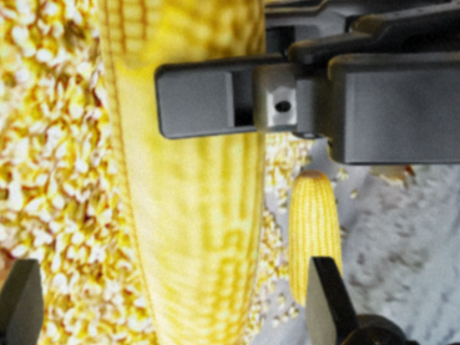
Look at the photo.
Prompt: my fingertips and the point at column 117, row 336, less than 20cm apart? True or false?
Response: false

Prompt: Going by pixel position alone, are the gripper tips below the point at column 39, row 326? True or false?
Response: false

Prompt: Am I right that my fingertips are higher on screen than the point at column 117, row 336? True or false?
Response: true

